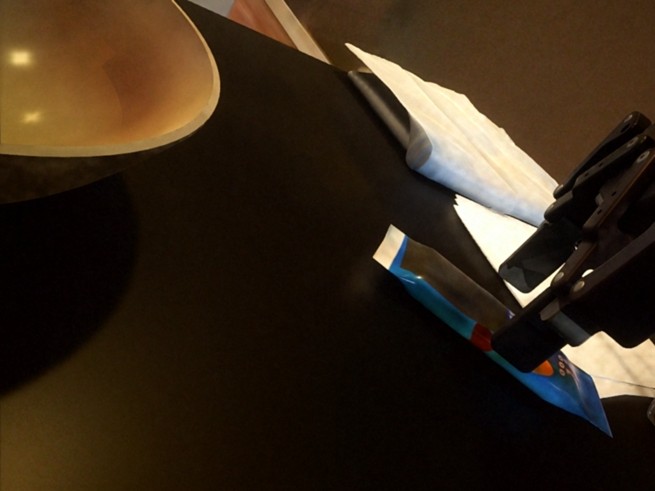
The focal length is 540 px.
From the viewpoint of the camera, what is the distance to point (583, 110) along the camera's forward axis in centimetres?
187.0

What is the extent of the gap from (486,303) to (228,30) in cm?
26.8

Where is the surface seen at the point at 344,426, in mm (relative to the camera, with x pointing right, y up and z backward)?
(6, -61, -183)

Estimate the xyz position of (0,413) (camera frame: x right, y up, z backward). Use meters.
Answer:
(-0.075, -0.039, -0.125)

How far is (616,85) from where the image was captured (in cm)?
179.6

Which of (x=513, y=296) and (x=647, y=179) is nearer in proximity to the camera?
(x=647, y=179)

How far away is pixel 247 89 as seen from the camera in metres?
0.338

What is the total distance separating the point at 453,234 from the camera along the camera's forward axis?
36.3cm

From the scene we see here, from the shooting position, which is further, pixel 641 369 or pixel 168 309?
pixel 641 369

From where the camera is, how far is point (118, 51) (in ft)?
0.652

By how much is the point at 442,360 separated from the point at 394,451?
6.7 cm

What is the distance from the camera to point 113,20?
202mm

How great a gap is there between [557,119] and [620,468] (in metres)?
1.883

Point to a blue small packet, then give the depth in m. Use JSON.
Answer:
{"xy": [473, 302], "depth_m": 0.266}

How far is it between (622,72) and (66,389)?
2040 mm

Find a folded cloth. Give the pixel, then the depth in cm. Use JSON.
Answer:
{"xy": [490, 163], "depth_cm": 47.5}

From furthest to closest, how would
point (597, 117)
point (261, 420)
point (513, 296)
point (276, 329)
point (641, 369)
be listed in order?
1. point (597, 117)
2. point (641, 369)
3. point (513, 296)
4. point (276, 329)
5. point (261, 420)

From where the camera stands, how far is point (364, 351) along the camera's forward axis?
21.8 cm

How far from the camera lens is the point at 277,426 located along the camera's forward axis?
0.167 metres
